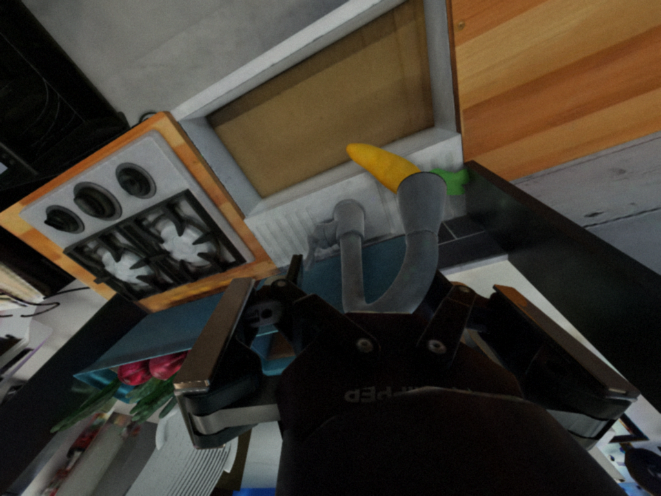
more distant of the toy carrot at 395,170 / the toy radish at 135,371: the toy radish
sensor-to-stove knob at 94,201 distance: 30 centimeters
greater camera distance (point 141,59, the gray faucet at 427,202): point 141,59
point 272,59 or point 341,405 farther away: point 272,59
